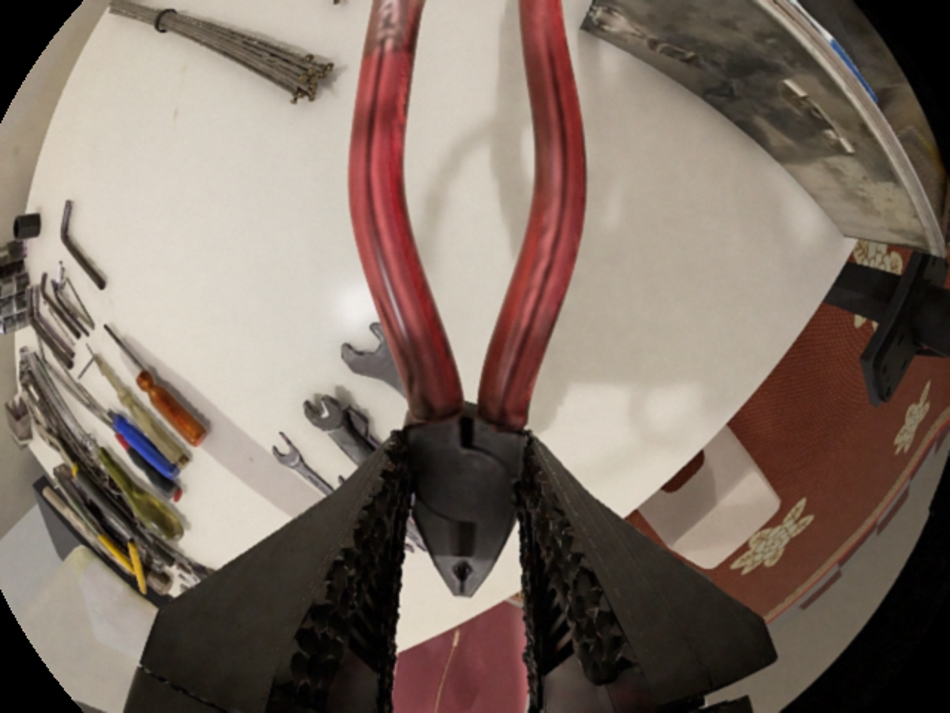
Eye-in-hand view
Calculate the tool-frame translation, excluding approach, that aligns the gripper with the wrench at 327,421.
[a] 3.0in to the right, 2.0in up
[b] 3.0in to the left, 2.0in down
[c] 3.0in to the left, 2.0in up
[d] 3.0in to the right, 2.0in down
[b]
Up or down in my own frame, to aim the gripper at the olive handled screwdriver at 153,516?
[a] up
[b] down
[b]
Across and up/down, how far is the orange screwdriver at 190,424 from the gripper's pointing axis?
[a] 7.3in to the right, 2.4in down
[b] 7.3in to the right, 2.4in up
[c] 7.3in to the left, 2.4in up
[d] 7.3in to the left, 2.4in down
[d]
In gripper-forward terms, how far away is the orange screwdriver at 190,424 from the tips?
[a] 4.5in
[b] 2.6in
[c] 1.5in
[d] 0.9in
[b]
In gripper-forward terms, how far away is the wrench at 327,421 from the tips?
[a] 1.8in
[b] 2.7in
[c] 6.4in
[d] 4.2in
[b]
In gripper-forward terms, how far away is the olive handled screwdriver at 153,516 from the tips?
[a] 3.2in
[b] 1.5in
[b]
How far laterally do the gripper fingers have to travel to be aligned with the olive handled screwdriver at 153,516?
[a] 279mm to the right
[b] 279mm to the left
[b]
